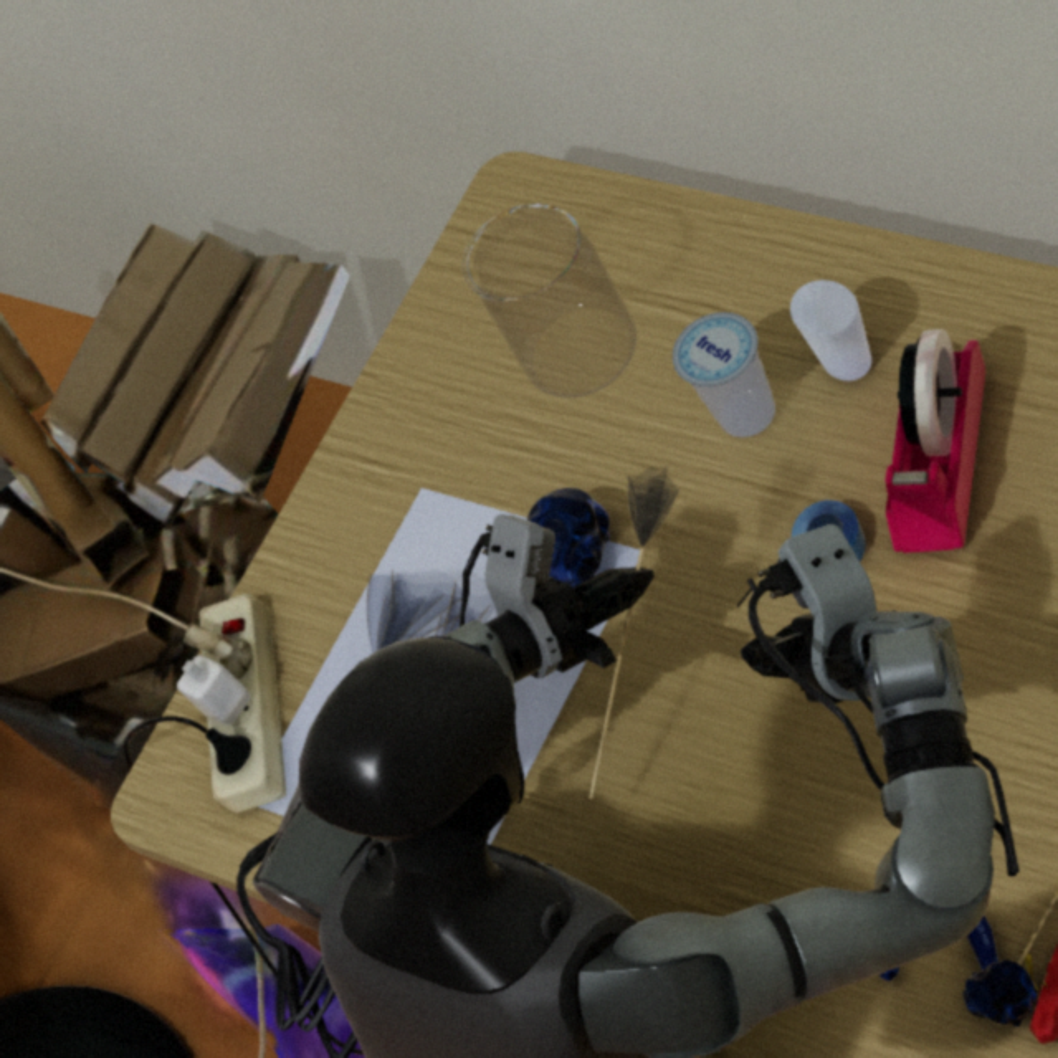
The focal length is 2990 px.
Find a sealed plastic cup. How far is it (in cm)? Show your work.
Position in the image: (733, 352)
Opposite edges: (706, 315), (737, 436)
Apparent span = sqrt((737 - 706)^2 + (436 - 315)^2) = 125 px
True span: about 10.7 cm
Depth = focal length * true span / apparent span = 2990 * 10.7 / 125 = 255.9 cm
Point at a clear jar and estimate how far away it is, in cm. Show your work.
Position in the image: (589, 329)
Opposite edges: (499, 215), (607, 386)
Apparent span = sqrt((607 - 499)^2 + (386 - 215)^2) = 202 px
True span: about 17.2 cm
Depth = focal length * true span / apparent span = 2990 * 17.2 / 202 = 254.6 cm
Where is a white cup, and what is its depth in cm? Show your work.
Position in the image: (832, 311)
Opposite edges: (807, 284), (866, 372)
Apparent span = sqrt((866 - 807)^2 + (372 - 284)^2) = 106 px
True span: about 9.0 cm
Depth = focal length * true span / apparent span = 2990 * 9.0 / 106 = 253.9 cm
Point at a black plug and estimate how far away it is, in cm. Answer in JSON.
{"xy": [225, 749], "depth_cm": 239.8}
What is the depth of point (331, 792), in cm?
178.6
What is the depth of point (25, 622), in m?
3.206
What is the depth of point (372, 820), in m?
1.777
